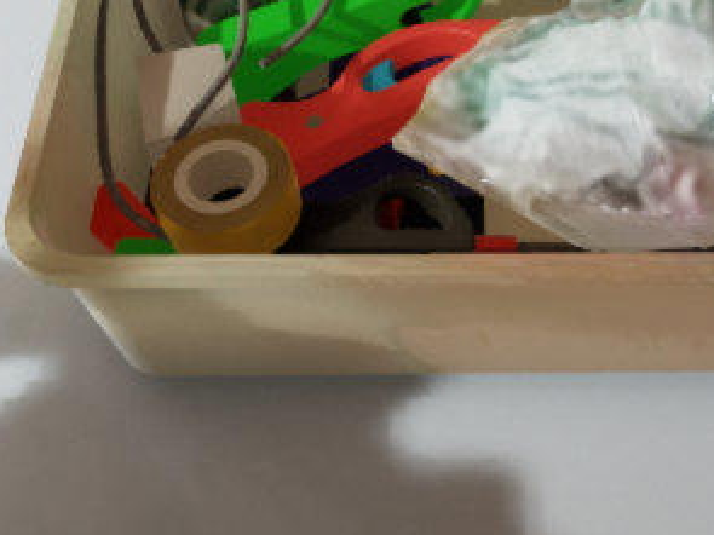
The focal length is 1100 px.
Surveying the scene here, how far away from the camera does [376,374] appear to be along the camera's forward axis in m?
0.37

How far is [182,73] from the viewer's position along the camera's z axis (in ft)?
1.20

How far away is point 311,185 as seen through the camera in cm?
38.8

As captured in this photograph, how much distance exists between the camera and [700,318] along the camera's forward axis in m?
0.33

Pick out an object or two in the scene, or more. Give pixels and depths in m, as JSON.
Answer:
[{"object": "small white block", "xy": [185, 81], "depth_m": 0.363}]

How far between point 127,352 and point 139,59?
97 mm

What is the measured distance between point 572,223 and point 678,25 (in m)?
0.06

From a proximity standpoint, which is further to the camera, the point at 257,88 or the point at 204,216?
the point at 257,88

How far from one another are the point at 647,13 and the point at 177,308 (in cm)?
15.8

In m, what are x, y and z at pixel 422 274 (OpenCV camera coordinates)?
(0.018, 0.002, 0.295)

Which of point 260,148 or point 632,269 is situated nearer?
point 632,269

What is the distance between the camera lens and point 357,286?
30.0cm

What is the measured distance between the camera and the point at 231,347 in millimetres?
352

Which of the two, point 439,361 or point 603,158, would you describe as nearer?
point 603,158

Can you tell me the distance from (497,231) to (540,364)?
0.06 m

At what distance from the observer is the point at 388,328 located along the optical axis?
33.8 centimetres

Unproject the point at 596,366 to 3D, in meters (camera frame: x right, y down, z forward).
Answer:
(0.080, 0.033, 0.364)

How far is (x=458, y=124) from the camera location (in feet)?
1.01
